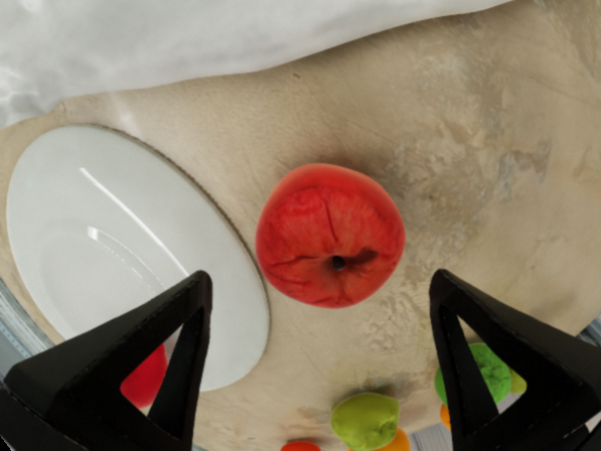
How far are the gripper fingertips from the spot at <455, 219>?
about 0.103 m
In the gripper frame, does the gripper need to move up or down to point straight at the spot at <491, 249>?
down
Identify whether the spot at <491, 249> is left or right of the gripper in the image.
right
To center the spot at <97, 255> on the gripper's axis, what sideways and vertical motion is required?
0.137 m left, 0.012 m down
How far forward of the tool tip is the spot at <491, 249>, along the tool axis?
about 0.062 m
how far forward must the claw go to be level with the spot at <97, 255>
about 0.026 m
